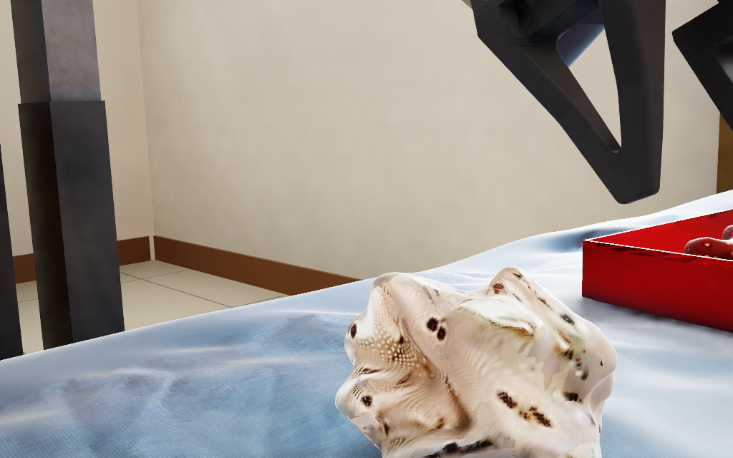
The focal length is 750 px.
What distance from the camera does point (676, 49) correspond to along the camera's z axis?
141.1 centimetres

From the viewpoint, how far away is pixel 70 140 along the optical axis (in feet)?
2.189

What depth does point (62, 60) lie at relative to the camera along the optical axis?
65.8 centimetres

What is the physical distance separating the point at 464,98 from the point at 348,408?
1615 millimetres

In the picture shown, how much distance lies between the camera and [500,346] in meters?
0.224

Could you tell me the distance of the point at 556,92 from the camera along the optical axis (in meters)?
0.233

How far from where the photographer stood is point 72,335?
27.00 inches

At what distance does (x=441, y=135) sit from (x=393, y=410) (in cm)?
166.2

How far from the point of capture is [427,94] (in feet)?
6.168

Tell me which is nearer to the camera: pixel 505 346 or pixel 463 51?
pixel 505 346

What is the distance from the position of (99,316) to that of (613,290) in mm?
477

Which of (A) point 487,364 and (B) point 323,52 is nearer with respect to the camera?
(A) point 487,364

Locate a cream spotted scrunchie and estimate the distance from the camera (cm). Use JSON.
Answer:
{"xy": [421, 343], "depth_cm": 23.5}

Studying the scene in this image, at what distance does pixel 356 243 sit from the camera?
2154mm

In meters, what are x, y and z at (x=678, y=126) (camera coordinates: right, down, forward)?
(0.595, -0.196, 1.428)

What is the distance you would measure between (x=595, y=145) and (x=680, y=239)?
316 mm

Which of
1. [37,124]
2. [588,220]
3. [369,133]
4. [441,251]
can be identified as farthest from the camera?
[369,133]

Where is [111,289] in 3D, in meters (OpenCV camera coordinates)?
(-0.241, 0.057, 0.707)
